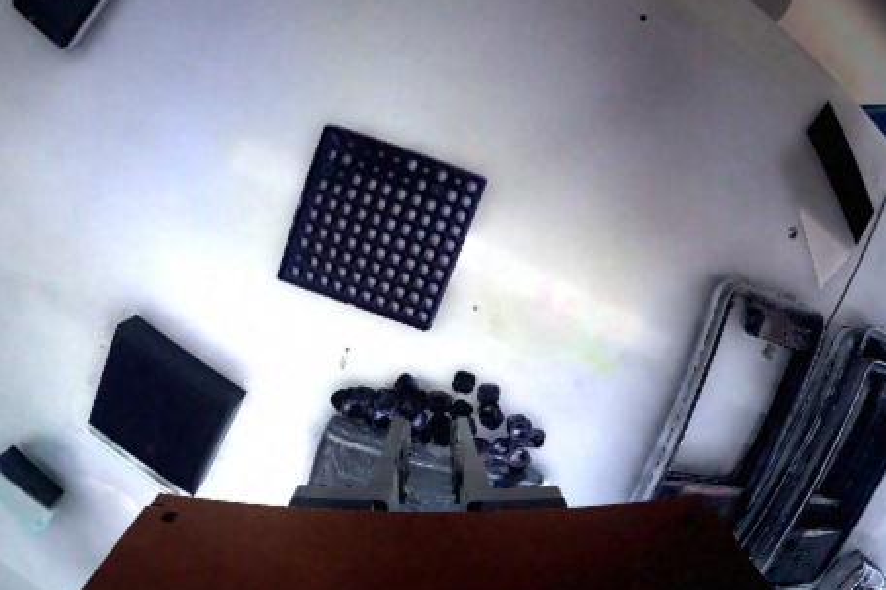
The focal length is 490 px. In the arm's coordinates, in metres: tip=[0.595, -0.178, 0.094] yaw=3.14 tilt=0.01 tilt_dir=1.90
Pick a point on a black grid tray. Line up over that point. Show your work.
Black grid tray: at (339, 241)
Going straight down, the gripper lands at: (431, 384)
Error right in the image ~ -0.042 m
Error up in the image ~ 0.075 m
Image right, in the arm's axes = (cos(yaw), sin(yaw)) = (cos(3.14), sin(3.14)) = (-1.000, 0.002)
Image up, in the arm's axes = (-sin(yaw), cos(yaw)) = (-0.002, -1.000)
Move = error right * image right + error up * image up = -0.042 * (-1.000, 0.002) + 0.075 * (-0.002, -1.000) = (0.042, -0.075) m
New position = tip + move = (0.595, -0.178) + (0.042, -0.075) = (0.637, -0.253) m
Length of the move = sqrt(0.042**2 + (-0.075)**2) = 0.086 m
Lined up to begin with (within 0.02 m)? 0.086 >= 0.02, so no
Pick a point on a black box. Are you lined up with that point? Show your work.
Black box: at (133, 401)
Going straight down, the gripper lands at: (431, 384)
Error right in the image ~ -0.164 m
Error up in the image ~ -0.004 m
Image right, in the arm's axes = (cos(yaw), sin(yaw)) = (cos(3.14), sin(3.14)) = (-1.000, 0.002)
Image up, in the arm's axes = (-sin(yaw), cos(yaw)) = (-0.002, -1.000)
Move = error right * image right + error up * image up = -0.164 * (-1.000, 0.002) + (-0.004) * (-0.002, -1.000) = (0.164, 0.004) m
New position = tip + move = (0.595, -0.178) + (0.164, 0.004) = (0.759, -0.174) m
Length of the move = sqrt(0.164**2 + 0.004**2) = 0.164 m
Lined up (within 0.02 m)? 0.164 >= 0.02, so no
